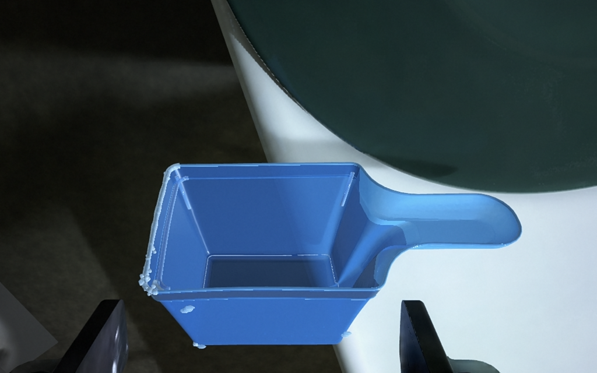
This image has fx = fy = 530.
Where is point x=444, y=39 left-right relative to the gripper fingers, and how far? No need to be exact. Reply in plain English. The arm's lateral step to align the jaws with point x=444, y=39 is 6 cm right.
Give me the side offset to point x=543, y=370, measured from the fingertips. No need to be exact. Reply in plain English. The lateral offset of point x=543, y=370 from the gripper fingertips is 14 cm right.
Tool tip moves 15 cm along its heading. Still short of point x=543, y=370 afterwards? True or false? False
vertical distance from gripper axis to point x=543, y=370 (tool frame)? No need to be exact. Reply in plain English. Viewed through the wrist-mounted camera, point x=543, y=370 is displaced vertically from the gripper's boresight by 9 cm down.
